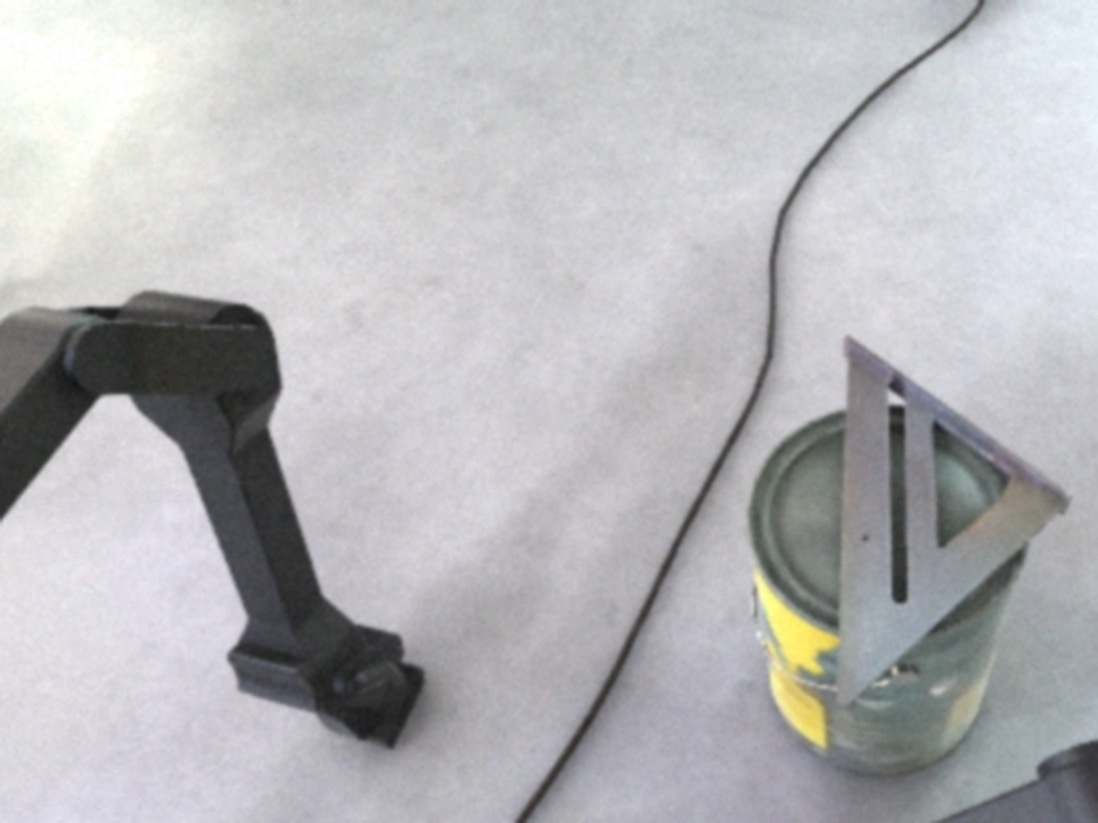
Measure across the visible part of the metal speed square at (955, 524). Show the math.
Actual span ≈ 11.1 cm
Opposite edges: (841, 522), (1042, 527)
Apparent span = √((1042 − 841)² + (527 − 522)²) = 201 px
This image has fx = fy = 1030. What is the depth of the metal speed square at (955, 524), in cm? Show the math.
Depth = focal length × actual span / apparent span = 1030 × 11.1 / 201 = 56.9 cm
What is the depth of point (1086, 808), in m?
0.342
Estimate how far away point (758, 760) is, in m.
0.780
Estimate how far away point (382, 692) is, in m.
0.760
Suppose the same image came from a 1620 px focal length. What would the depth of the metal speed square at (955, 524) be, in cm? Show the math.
Depth = focal length × actual span / apparent span = 1620 × 11.1 / 201 = 89.5 cm
